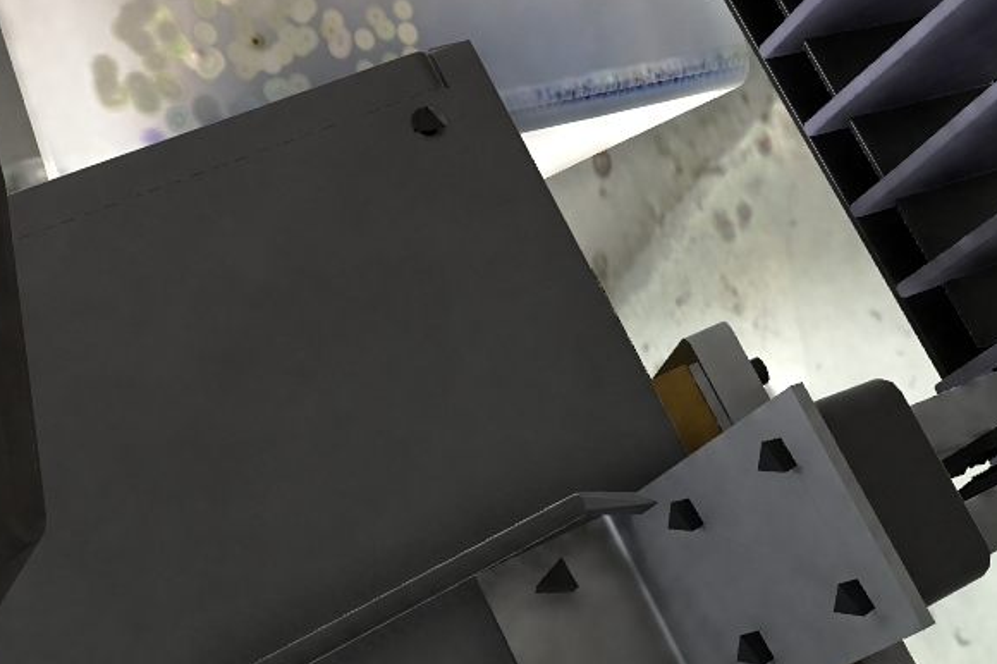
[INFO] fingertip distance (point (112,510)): 11 cm
